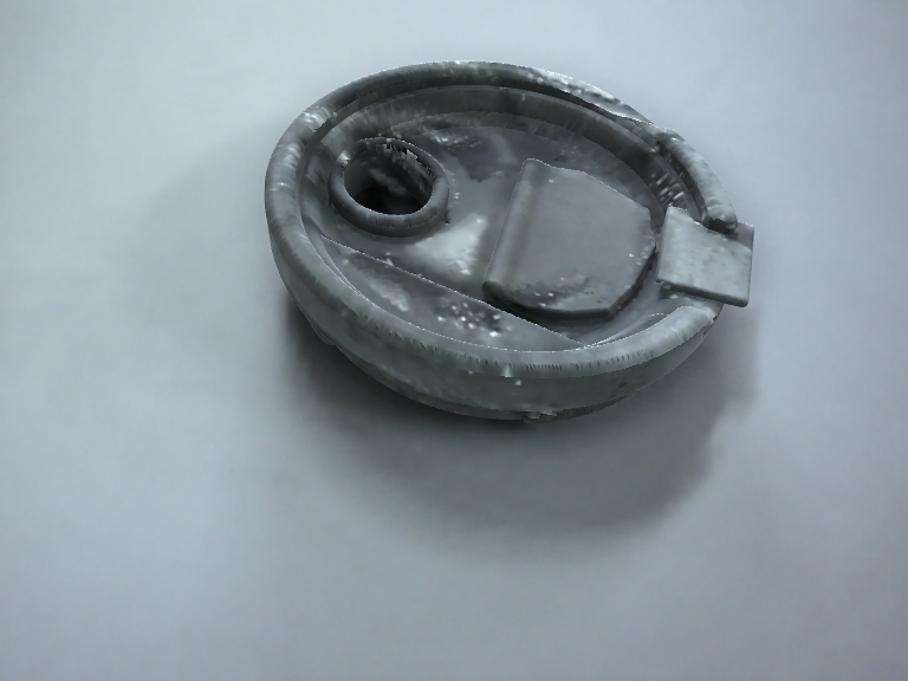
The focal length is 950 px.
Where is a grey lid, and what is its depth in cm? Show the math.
Location: (469, 208)
Edge pixels: (266, 214), (751, 269)
Span in the image = √((751 - 266)² + (269 - 214)²) = 488 px
Real span ≈ 8.7 cm
Distance = focal length × real span / span in the image = 950 × 8.7 / 488 = 16.9 cm
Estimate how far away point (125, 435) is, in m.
0.17
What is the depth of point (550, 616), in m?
0.15
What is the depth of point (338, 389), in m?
0.18
